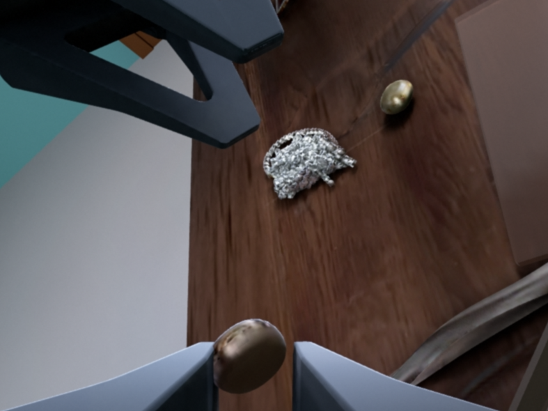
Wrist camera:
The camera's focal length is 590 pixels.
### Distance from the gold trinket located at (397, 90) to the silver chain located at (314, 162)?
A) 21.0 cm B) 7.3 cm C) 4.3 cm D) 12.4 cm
C

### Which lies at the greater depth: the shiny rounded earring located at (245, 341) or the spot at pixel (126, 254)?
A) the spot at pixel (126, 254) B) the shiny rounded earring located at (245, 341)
A

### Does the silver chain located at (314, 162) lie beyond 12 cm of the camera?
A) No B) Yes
B

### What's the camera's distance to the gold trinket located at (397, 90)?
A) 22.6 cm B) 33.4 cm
A

